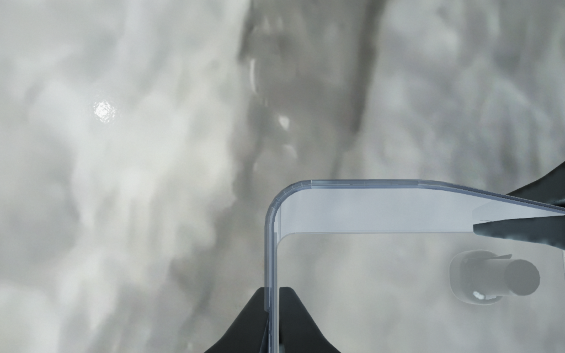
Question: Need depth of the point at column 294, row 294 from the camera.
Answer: Around 0.120 m.

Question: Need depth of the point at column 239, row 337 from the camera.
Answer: Around 0.094 m.

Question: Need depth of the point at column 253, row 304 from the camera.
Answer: Around 0.112 m.

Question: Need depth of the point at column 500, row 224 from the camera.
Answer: Around 0.170 m.

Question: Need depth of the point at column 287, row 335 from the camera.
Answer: Around 0.095 m.

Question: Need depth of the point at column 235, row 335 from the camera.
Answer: Around 0.095 m.

